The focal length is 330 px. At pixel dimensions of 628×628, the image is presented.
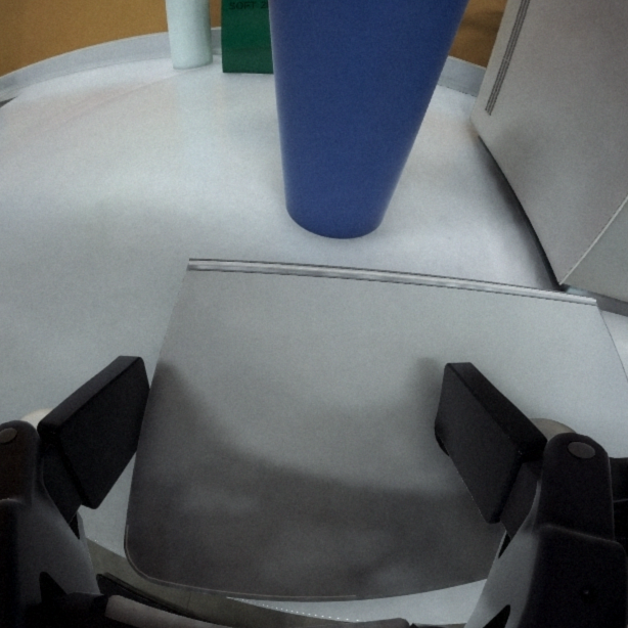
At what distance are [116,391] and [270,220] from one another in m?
0.137

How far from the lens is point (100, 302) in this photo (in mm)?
142

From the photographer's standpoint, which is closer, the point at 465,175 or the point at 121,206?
the point at 121,206

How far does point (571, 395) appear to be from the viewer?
8.9 cm

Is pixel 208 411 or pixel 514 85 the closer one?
pixel 208 411

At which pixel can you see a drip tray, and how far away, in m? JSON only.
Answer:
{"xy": [251, 267], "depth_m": 0.108}

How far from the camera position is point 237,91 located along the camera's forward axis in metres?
0.309

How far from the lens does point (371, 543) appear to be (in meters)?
0.064

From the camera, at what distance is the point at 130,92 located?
12.64 inches

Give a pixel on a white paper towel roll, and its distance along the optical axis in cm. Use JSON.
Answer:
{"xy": [194, 23], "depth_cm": 31.9}

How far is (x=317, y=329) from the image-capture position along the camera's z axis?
0.096 meters

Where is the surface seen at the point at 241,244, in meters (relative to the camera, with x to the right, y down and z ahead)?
(-0.037, -0.036, 0.169)

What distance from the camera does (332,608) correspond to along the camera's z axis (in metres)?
0.081

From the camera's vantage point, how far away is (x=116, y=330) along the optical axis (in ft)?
0.440

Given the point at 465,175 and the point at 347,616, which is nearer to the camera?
the point at 347,616

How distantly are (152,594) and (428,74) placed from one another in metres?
1.119

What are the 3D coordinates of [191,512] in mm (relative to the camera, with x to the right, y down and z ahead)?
(-29, 46, 65)

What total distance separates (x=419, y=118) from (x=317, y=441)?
133 mm

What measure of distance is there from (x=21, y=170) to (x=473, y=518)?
0.406 metres
